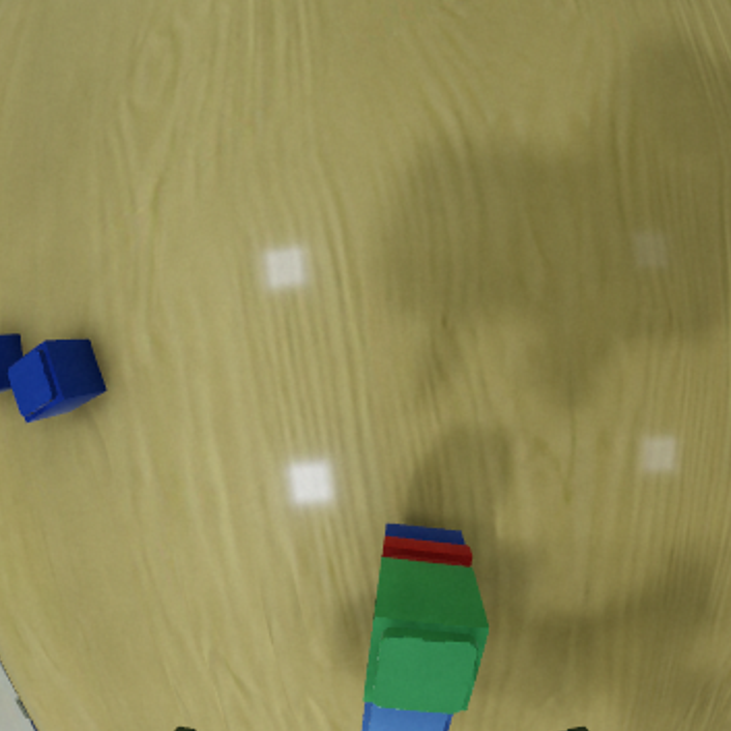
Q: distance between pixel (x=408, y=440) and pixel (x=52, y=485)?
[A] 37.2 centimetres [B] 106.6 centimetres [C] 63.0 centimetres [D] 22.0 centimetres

[D] 22.0 centimetres

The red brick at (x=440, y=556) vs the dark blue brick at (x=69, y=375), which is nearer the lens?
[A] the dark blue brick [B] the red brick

[B] the red brick

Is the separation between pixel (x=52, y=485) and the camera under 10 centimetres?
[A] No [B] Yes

[A] No

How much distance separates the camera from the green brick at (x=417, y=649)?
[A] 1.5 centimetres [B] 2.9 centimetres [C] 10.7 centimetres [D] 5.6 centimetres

[C] 10.7 centimetres

